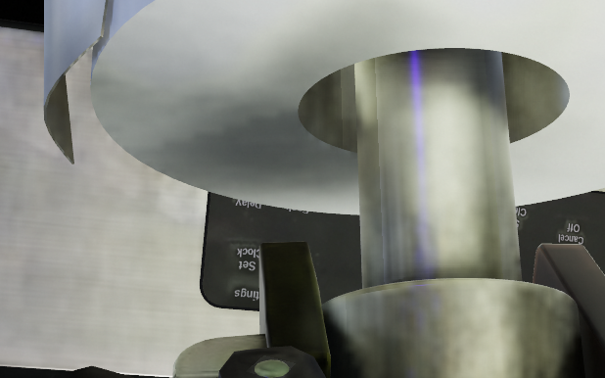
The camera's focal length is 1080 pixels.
Would you say the point at column 343, row 108 sits under 42 cm away from the camera?
A: No
B: Yes
B
Which is the far one, the point at column 164, row 62 or the point at column 34, row 307?
A: the point at column 164, row 62
B: the point at column 34, row 307
B
Find the depth of the point at column 491, row 311.
A: 18.8 cm
B: 26.7 cm
C: 13.2 cm
C
Say whether the point at column 341, row 329 is located less than 30 cm from the camera that shot this.
A: Yes
B: No
A
Is it more than 70 cm from the camera to the point at column 239, row 329?
A: Yes
B: No
B
distance from camera to the point at column 425, row 122?
A: 14.8 cm
B: 10.3 cm
A
What is the distance between the point at column 239, row 329 and the point at column 164, row 62, measured point to point?
A: 37.1 cm
B: 57.0 cm
A
